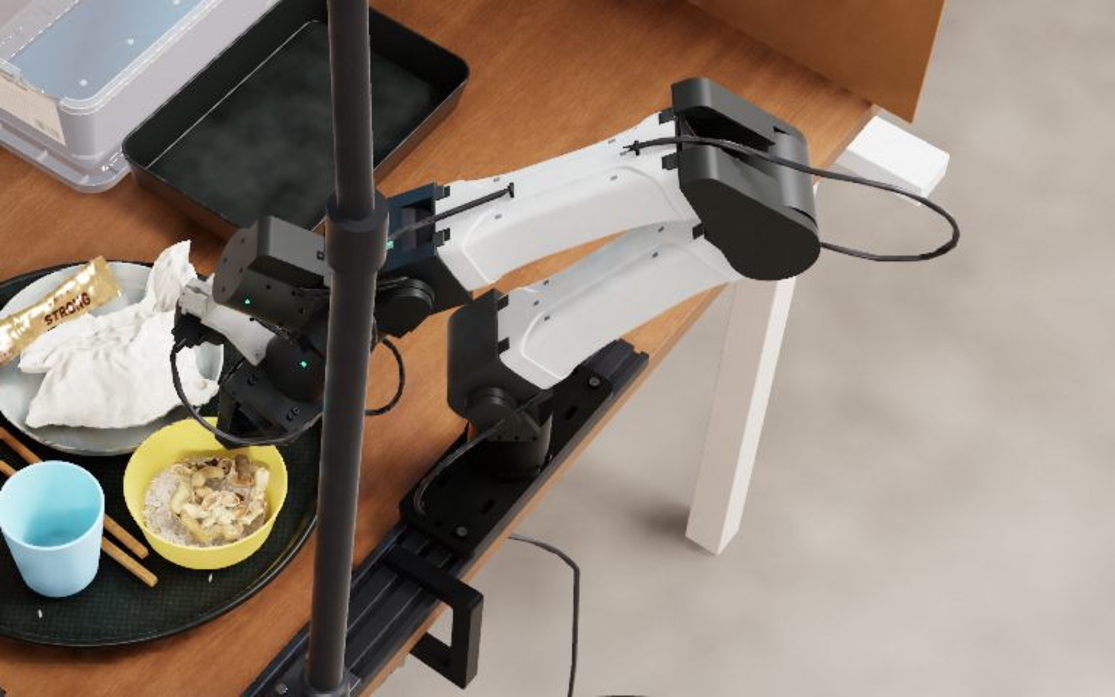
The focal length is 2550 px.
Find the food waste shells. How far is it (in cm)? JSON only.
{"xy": [257, 475], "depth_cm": 190.7}
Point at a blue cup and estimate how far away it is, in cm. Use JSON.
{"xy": [32, 511], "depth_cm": 187.7}
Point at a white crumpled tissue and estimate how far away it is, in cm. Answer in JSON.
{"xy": [127, 349], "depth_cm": 196.0}
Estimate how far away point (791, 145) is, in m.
1.735
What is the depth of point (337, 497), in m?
1.594
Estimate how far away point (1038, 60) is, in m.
3.328
